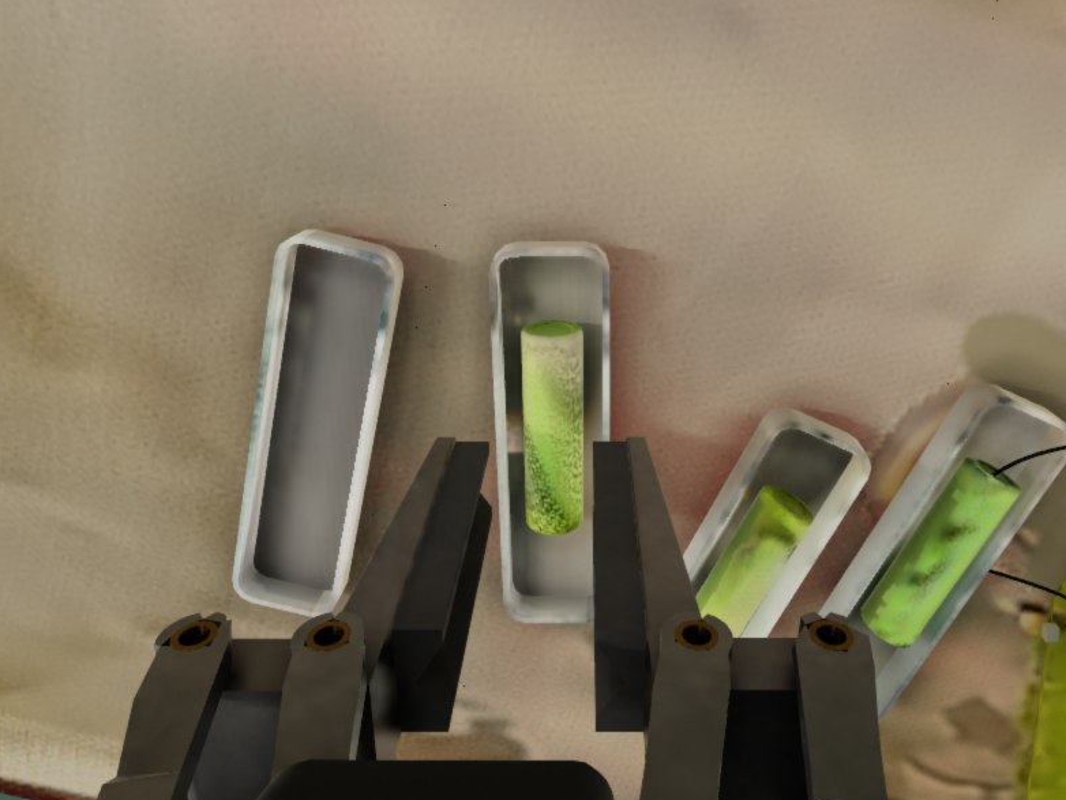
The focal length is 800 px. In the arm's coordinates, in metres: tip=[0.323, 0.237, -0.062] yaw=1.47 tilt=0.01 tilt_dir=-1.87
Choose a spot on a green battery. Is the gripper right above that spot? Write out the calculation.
Green battery: at (563, 410)
Spot straight below the gripper: (544, 453)
Gap right in the picture: about 0.005 m
Gap up in the picture: about 0.011 m
Picture right, in the arm's axes = (cos(yaw), sin(yaw)) = (cos(1.47), sin(1.47)) = (0.101, 0.995)
Picture up, in the arm's axes = (-sin(yaw), cos(yaw)) = (-0.995, 0.101)
Move = gap right * picture right + gap up * picture up = 0.005 * (0.101, 0.995) + 0.011 * (-0.995, 0.101) = (-0.010, 0.006) m
Goal = tip + move = (0.323, 0.237) + (-0.010, 0.006) = (0.313, 0.243) m
Length of the move = sqrt((-0.010)^2 + 0.006^2) = 0.012 m
Lined up (within 0.02 m)? 0.012 < 0.02, so yes
